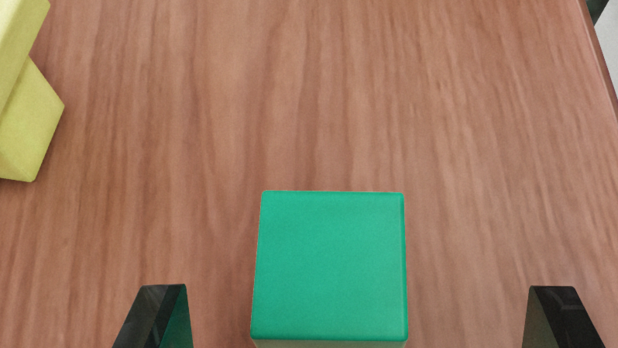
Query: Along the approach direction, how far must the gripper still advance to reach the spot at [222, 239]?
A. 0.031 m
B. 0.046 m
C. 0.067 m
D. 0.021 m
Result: C
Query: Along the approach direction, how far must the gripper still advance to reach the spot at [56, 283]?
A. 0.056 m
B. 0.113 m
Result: A
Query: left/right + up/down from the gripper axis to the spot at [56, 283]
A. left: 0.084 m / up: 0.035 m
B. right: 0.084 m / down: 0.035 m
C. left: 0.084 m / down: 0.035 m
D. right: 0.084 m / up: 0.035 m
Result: C
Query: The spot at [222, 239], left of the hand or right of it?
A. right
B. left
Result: B
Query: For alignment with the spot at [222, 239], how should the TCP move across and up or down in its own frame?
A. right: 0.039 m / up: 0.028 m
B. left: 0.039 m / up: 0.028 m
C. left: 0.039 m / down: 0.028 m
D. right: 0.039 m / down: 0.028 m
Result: C
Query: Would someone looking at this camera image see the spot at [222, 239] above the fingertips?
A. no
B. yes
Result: B
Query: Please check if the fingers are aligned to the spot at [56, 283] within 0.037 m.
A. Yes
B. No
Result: B
